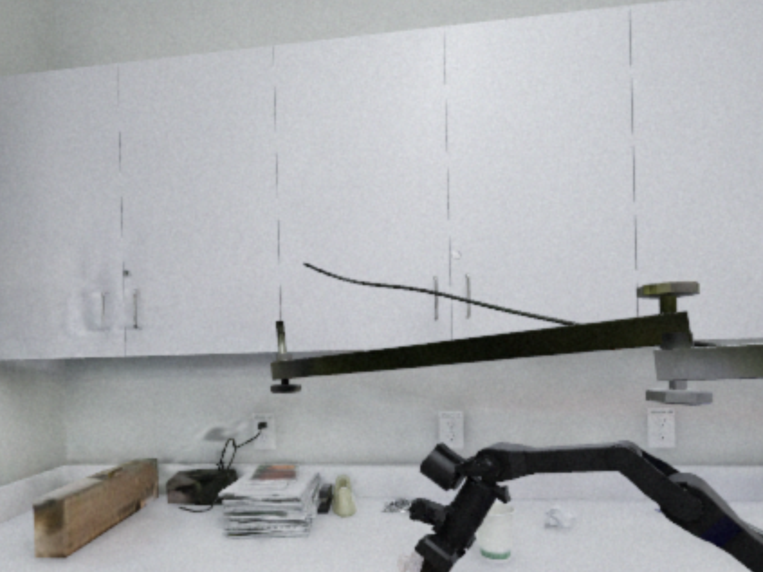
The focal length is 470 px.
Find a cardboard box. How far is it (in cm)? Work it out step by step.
Position in the image: (80, 511)
Endpoints: (82, 478), (105, 532)
Span in the image = √((105 - 82)² + (532 - 478)²) = 59 px
Actual span ≈ 15.1 cm
Distance from the camera = focal length × actual span / span in the image = 470 × 15.1 / 59 = 120.3 cm
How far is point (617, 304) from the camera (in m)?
1.102
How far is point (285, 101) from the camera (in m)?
1.200
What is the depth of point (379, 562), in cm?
100.9
